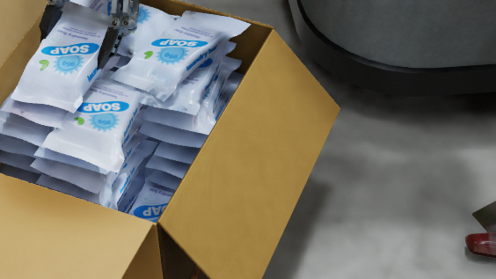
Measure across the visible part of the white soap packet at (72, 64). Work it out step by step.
Actual size ≈ 7.4 cm
Endpoints: (40, 44), (95, 78)
Size in the image = √((95 − 40)² + (78 − 44)²) = 65 px
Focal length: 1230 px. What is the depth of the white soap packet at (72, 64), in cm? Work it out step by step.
Distance from the camera = focal length × actual size ÷ size in the image = 1230 × 7.4 ÷ 65 = 140.0 cm
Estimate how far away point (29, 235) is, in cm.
119.9
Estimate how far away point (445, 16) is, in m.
1.514
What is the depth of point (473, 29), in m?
1.534
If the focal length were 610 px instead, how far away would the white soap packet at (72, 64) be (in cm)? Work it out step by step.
Distance from the camera = focal length × actual size ÷ size in the image = 610 × 7.4 ÷ 65 = 69.4 cm
